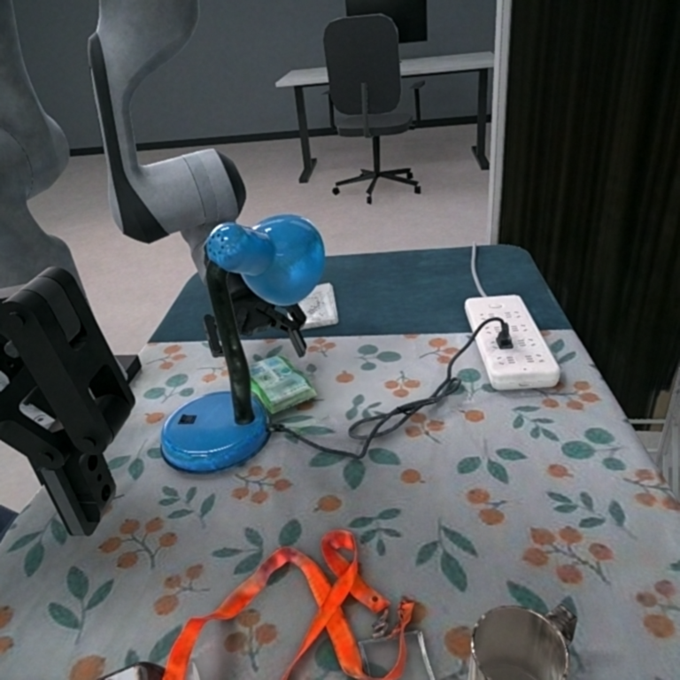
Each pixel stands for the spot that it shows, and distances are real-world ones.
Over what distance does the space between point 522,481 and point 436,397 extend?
0.159 m

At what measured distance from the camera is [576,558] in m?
0.547

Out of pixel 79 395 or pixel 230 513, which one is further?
pixel 230 513

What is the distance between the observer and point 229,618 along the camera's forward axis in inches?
20.38

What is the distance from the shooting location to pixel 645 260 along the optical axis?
50.80 inches

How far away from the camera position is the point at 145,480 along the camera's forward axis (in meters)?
0.695

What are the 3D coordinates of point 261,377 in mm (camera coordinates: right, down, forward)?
(-113, 54, 818)

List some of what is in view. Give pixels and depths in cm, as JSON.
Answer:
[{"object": "black power cord", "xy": [433, 399], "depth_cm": 74.1}, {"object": "blue desk lamp", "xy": [276, 261], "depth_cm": 67.3}, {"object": "orange lanyard", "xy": [356, 587], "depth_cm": 53.6}, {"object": "clear badge case", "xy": [380, 661], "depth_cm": 47.5}, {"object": "green tissue pack", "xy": [282, 380], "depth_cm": 80.7}]

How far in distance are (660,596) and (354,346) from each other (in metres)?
0.533

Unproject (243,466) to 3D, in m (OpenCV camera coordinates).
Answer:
(-0.120, 0.156, 0.701)

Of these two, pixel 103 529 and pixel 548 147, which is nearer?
pixel 103 529

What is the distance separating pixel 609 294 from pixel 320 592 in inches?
43.28

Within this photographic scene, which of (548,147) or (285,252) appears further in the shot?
(548,147)

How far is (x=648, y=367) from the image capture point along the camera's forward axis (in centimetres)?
143.6

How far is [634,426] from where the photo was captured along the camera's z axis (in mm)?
1538

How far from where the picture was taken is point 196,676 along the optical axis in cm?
44.6

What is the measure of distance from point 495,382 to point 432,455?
0.154m

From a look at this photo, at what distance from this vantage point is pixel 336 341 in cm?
93.5
